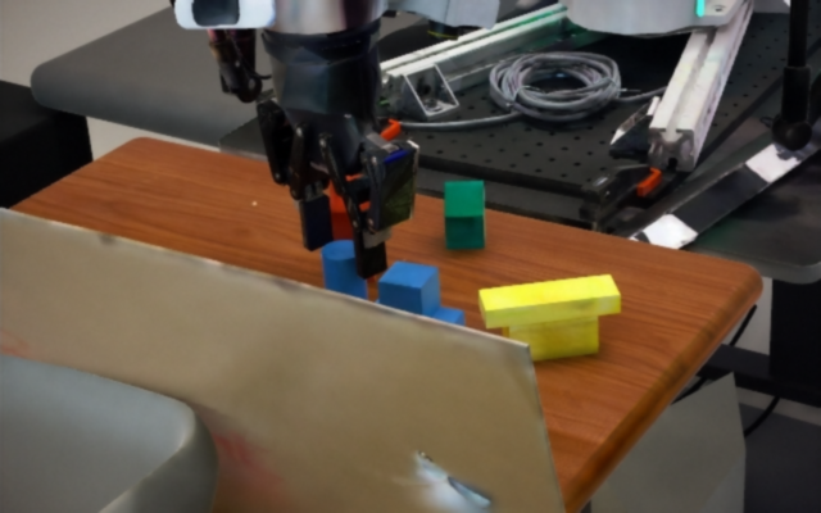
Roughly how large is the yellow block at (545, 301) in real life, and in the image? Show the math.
Physical span ≈ 9.2 cm
Opposite edges: (479, 309), (619, 293)
Span in the image = √((619 − 479)² + (309 − 293)²) = 141 px
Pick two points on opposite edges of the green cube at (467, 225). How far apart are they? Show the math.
Physical span ≈ 3.0 cm
Opposite edges: (445, 227), (484, 225)
Span in the image = √((484 − 445)² + (227 − 225)²) = 39 px
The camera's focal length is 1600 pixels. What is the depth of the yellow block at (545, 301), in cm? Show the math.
Depth = focal length × physical span ÷ span in the image = 1600 × 9.2 ÷ 141 = 104.4 cm
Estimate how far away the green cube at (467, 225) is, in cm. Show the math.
Depth = focal length × physical span ÷ span in the image = 1600 × 3.0 ÷ 39 = 123.1 cm
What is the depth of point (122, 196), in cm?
133.7
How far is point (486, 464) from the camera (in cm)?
85.9
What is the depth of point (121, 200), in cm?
133.1
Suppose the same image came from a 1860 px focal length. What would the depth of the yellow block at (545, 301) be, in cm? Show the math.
Depth = focal length × physical span ÷ span in the image = 1860 × 9.2 ÷ 141 = 121.4 cm
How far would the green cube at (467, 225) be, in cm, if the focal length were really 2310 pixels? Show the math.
Depth = focal length × physical span ÷ span in the image = 2310 × 3.0 ÷ 39 = 177.7 cm
